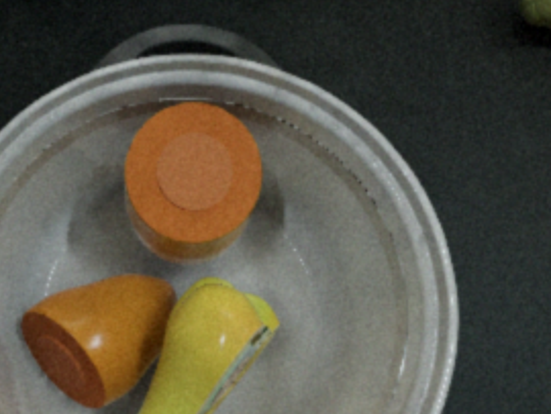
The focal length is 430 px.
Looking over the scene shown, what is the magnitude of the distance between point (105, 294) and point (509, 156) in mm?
157

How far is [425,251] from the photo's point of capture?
0.112 m

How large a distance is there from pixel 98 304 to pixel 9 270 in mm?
33

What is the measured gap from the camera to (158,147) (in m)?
0.109

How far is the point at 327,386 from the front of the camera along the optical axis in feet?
0.453

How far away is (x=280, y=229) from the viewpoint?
159 mm

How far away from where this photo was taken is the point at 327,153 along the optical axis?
0.125 metres

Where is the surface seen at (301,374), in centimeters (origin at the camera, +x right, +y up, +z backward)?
(0.7, -5.7, -14.3)

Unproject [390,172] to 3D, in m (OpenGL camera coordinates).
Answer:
(0.024, 0.006, -0.117)

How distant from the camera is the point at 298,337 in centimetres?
14.7

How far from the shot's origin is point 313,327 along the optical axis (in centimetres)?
15.0

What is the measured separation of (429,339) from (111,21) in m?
0.162

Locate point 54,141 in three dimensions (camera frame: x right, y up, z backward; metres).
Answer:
(-0.058, 0.017, -0.107)

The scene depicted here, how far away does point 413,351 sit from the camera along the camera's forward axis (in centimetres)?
10.7

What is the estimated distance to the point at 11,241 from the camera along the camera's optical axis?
11.0cm
